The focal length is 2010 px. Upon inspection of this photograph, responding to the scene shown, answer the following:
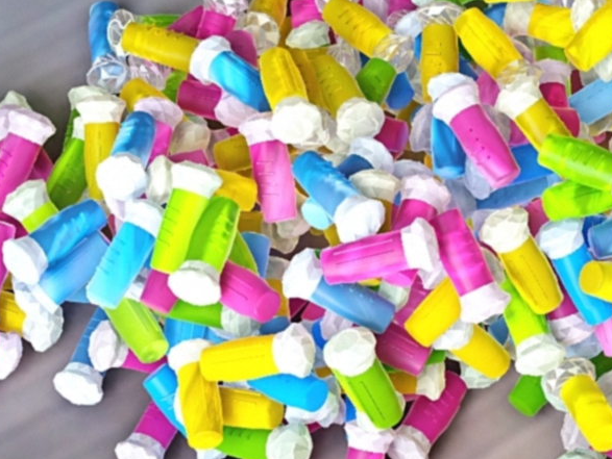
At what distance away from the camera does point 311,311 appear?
1061 mm

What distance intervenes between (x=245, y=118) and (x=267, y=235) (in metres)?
0.065

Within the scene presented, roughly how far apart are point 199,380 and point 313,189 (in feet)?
0.355

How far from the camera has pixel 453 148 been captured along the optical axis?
1.016 m

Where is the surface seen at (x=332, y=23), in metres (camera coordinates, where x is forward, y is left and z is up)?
(1.099, -0.014, 0.113)

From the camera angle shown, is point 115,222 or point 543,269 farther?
point 115,222

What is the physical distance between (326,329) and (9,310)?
0.580 ft

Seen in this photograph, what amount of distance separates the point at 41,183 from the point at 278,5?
186mm

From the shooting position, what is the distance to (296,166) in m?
0.985

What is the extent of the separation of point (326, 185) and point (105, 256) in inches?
4.60

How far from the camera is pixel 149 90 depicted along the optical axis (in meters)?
1.094

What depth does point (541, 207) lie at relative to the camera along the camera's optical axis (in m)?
1.001

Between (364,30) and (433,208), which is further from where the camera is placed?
(364,30)

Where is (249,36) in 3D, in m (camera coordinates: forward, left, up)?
(1.099, 0.031, 0.105)

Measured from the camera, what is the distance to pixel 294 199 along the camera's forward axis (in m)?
1.028

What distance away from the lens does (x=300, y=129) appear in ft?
3.312

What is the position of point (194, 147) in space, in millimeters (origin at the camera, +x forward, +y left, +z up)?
(1079, 59, 44)

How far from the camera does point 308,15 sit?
3.702ft

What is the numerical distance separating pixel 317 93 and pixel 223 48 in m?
0.063

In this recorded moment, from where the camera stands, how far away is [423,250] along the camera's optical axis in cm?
94.5

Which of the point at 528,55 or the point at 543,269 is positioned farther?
the point at 528,55
